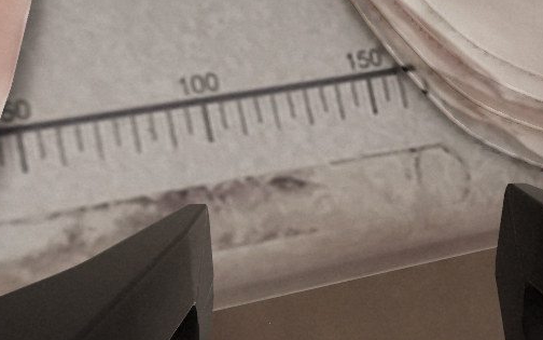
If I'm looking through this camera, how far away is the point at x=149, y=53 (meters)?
0.24m
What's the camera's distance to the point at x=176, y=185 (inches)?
9in
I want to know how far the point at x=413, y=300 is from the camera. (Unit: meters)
1.04m
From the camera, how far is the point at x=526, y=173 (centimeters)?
26cm
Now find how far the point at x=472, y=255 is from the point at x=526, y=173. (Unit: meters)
0.84m
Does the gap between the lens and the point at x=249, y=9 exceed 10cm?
Yes
